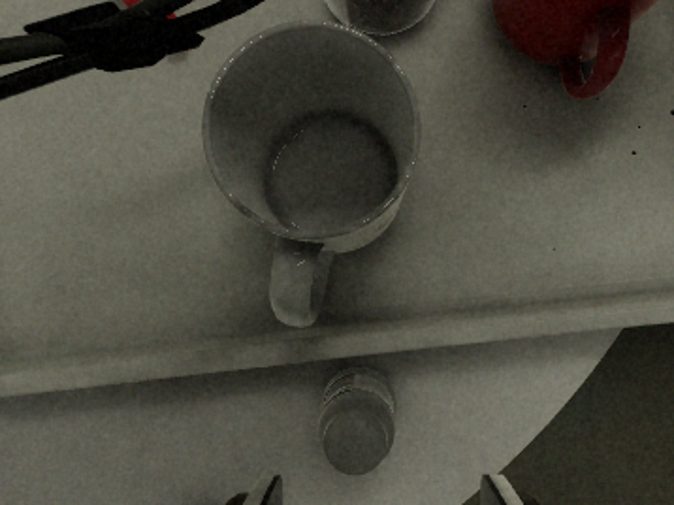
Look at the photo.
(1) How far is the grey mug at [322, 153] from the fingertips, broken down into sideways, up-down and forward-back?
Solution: Left 32 millimeters, up 141 millimeters and forward 113 millimeters.
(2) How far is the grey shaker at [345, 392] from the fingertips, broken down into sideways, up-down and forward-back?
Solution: Left 17 millimeters, up 16 millimeters and forward 78 millimeters.
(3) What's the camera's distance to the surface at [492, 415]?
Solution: 284 millimeters.
